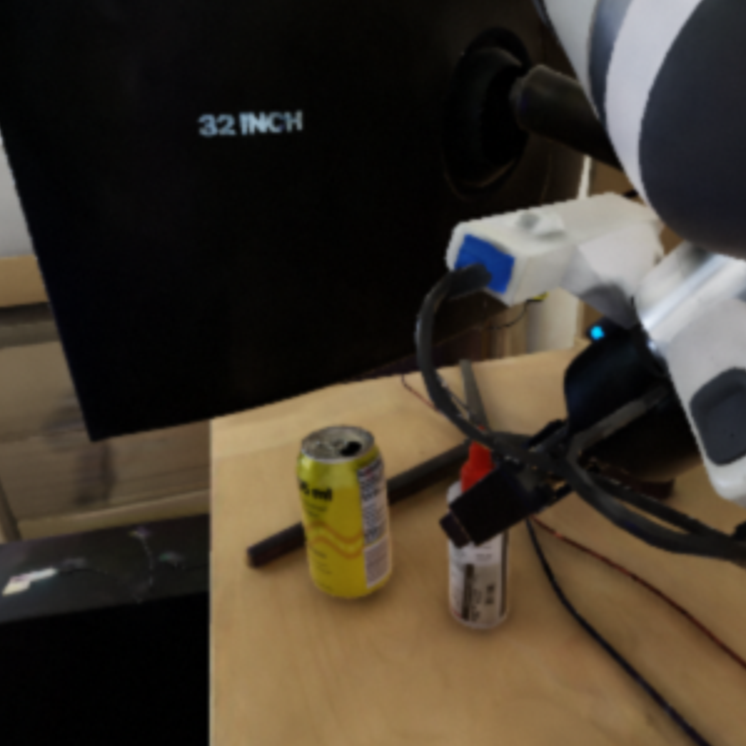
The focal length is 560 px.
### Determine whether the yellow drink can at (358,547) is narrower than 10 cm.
yes

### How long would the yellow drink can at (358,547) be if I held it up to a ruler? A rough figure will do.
13 cm

